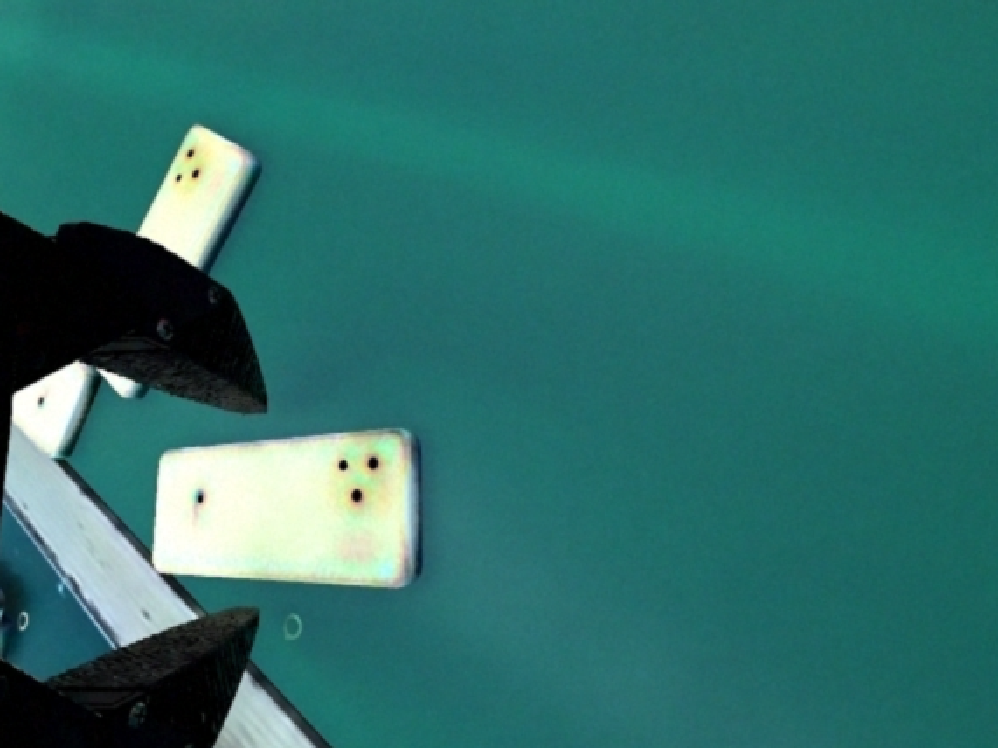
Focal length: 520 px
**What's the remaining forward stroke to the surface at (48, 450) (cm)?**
Estimated 4 cm.

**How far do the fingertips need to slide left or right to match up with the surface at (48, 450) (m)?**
0.13 m to the left, approximately.

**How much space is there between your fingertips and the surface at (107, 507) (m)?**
My estimate: 0.10 m.

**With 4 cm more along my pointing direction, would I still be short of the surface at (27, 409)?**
yes

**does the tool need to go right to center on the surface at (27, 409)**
no

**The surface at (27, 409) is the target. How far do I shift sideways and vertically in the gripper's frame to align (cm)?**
Move 15 cm to the left and 5 cm up.

